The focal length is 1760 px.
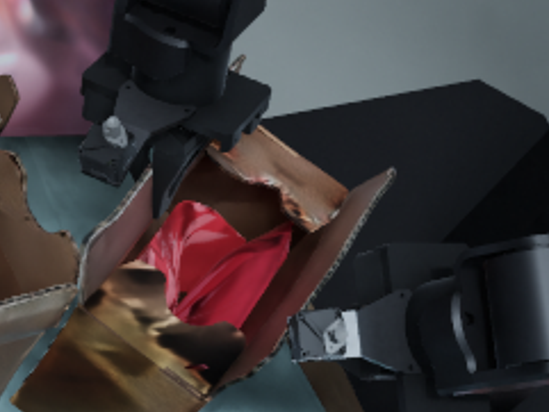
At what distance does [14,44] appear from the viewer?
1.30m

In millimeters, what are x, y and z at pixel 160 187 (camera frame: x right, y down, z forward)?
(-71, -11, 1090)

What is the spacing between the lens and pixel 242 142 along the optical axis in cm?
120.2

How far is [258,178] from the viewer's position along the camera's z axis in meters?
1.19

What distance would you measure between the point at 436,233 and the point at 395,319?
0.86 metres

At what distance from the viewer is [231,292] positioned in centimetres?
115.5

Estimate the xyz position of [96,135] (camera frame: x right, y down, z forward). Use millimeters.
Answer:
(-101, -40, 994)

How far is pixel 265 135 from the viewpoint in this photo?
121.1 centimetres

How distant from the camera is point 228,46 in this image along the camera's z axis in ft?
3.42

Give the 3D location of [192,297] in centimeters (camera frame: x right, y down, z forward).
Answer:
(-5.5, 6.1, 117.6)

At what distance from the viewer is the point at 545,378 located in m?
0.91

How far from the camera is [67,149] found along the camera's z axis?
1311mm

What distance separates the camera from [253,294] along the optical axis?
115.3 cm
